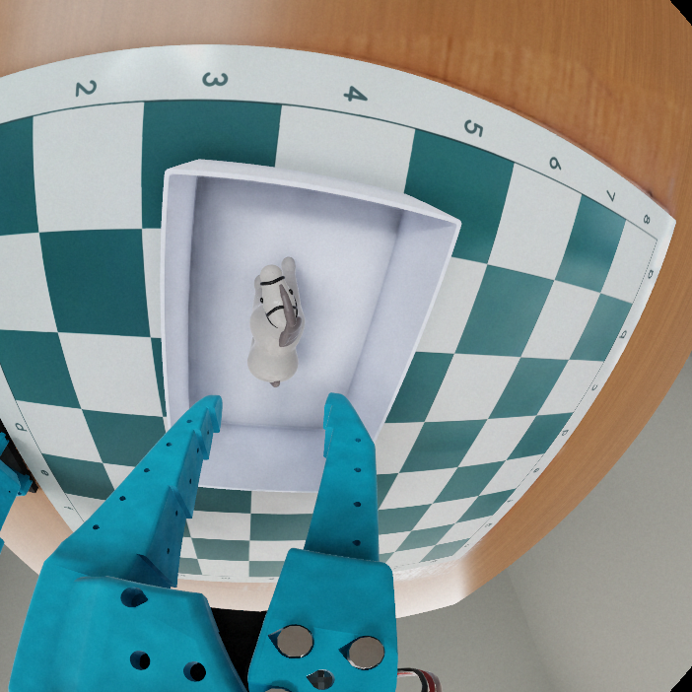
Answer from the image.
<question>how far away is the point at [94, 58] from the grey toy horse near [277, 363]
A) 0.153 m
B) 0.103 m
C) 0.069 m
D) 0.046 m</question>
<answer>A)</answer>
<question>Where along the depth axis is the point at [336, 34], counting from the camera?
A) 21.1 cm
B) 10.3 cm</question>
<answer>B)</answer>
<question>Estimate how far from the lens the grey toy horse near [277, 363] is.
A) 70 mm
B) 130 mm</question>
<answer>B)</answer>
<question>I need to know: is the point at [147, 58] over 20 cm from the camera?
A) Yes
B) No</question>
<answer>B)</answer>
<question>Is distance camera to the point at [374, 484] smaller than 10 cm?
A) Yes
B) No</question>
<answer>A)</answer>
